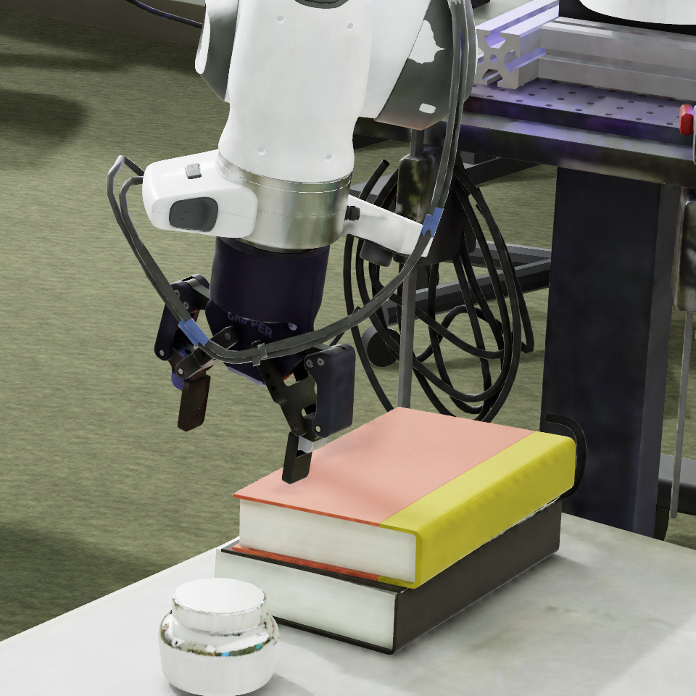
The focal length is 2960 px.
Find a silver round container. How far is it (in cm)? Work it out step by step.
Position in the image: (250, 660)
Edge pixels: (159, 652), (276, 654)
Span in pixels = √((276 - 159)² + (654 - 652)²) = 117 px
True span ≈ 7.8 cm
Depth = focal length × true span / span in pixels = 2960 × 7.8 / 117 = 197.3 cm
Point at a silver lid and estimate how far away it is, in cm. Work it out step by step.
Position in the image: (193, 607)
Edge pixels: (172, 605), (266, 605)
Span in pixels = 266 - 172 = 94 px
True span ≈ 6.3 cm
Depth = focal length × true span / span in pixels = 2960 × 6.3 / 94 = 198.4 cm
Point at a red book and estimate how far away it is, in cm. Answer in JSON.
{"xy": [396, 470], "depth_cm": 214.6}
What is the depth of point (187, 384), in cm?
199.3
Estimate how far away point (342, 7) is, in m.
1.83
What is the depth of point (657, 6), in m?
2.36
